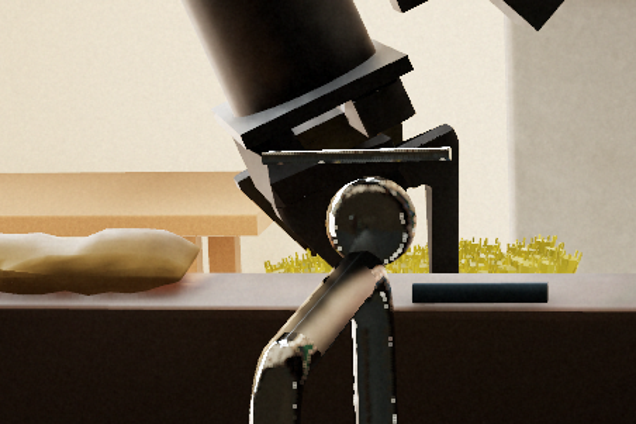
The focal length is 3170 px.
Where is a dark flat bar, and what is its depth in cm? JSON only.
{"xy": [533, 289], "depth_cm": 102.9}
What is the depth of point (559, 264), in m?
1.17
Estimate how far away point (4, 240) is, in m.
1.10
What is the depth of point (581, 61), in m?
1.90
